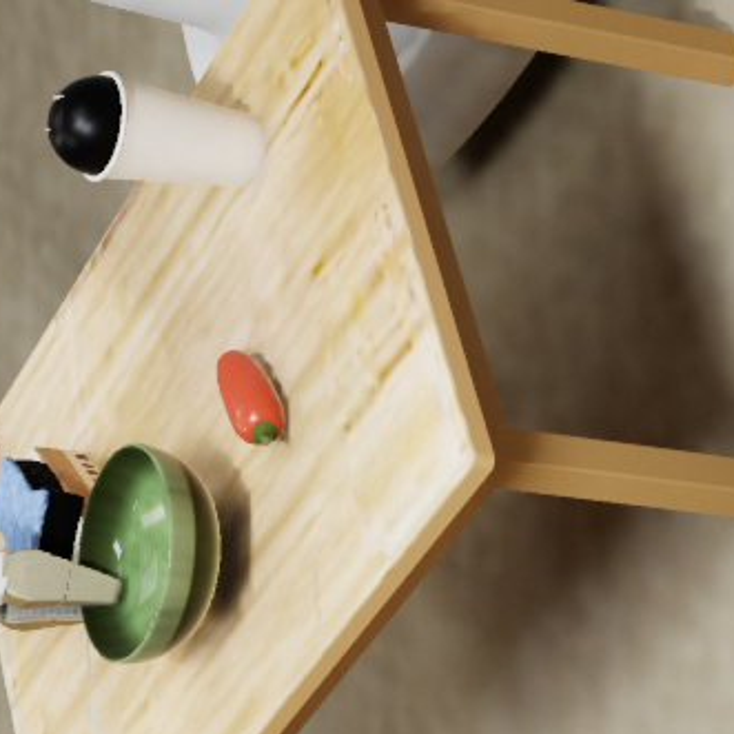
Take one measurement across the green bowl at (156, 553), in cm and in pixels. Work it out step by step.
True span ≈ 18.0 cm
Edge pixels: (148, 446), (148, 660)
Span in the image = 660 - 446 = 214 px
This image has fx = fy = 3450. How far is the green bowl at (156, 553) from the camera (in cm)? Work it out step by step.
Depth = focal length * true span / span in the image = 3450 * 18.0 / 214 = 290.2 cm
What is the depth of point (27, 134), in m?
4.600
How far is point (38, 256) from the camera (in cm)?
453.7
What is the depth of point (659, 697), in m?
3.188
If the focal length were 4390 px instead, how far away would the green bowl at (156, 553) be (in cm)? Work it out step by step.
Depth = focal length * true span / span in the image = 4390 * 18.0 / 214 = 369.3 cm
